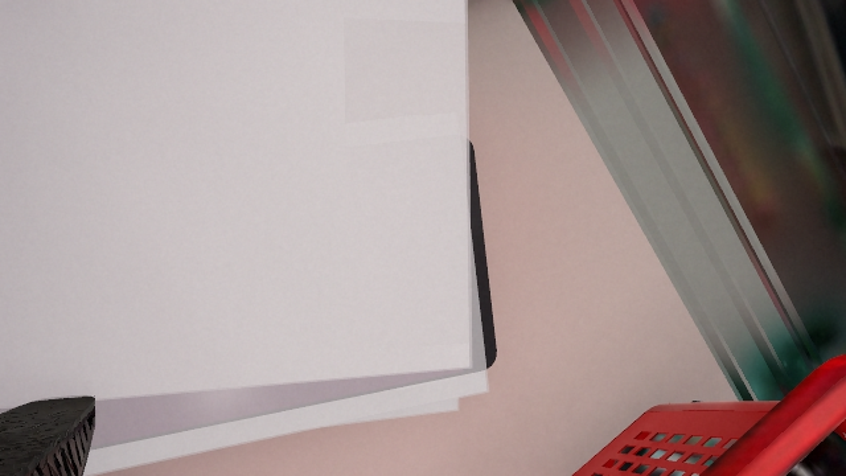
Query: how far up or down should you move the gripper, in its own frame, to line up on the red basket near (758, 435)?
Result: Just 7.1 cm down.
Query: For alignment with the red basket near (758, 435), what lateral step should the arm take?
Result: Should be 16.3 cm to the right.
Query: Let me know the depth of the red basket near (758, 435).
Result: 25.8 cm, roughly.
